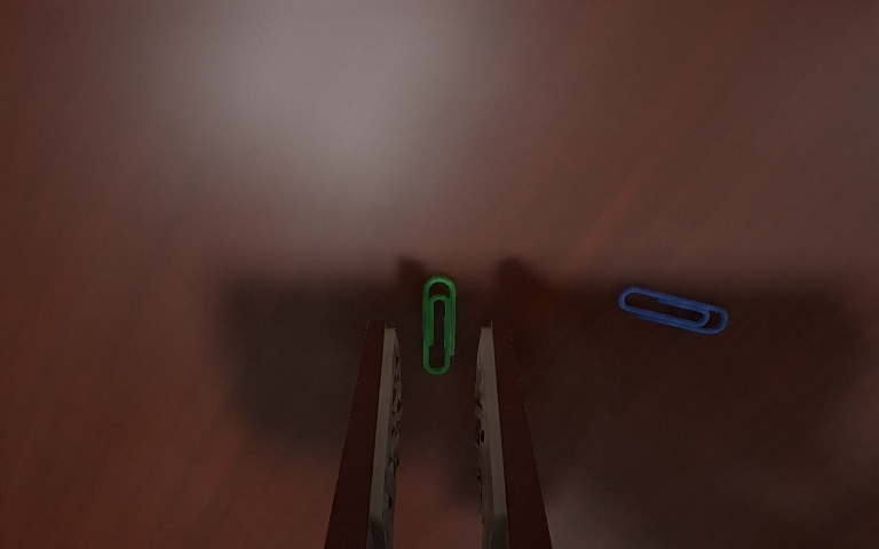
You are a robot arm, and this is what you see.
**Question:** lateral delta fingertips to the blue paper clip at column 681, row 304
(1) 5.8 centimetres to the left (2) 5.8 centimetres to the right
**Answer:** (2) 5.8 centimetres to the right

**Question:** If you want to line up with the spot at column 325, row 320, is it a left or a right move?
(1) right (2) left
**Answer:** (2) left

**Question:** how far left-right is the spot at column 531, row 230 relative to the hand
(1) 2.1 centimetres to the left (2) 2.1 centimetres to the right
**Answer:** (2) 2.1 centimetres to the right

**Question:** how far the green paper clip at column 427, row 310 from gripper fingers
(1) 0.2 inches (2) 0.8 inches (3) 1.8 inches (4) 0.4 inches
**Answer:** (2) 0.8 inches

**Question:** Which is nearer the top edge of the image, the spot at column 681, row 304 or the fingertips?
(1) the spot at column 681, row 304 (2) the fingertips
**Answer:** (1) the spot at column 681, row 304

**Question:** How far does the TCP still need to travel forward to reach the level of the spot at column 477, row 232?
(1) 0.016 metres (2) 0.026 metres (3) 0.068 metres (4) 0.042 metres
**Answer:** (2) 0.026 metres

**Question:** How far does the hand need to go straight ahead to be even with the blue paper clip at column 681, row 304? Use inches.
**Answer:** 0.7 inches.

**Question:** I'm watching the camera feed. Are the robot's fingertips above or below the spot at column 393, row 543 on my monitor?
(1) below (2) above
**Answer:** (2) above

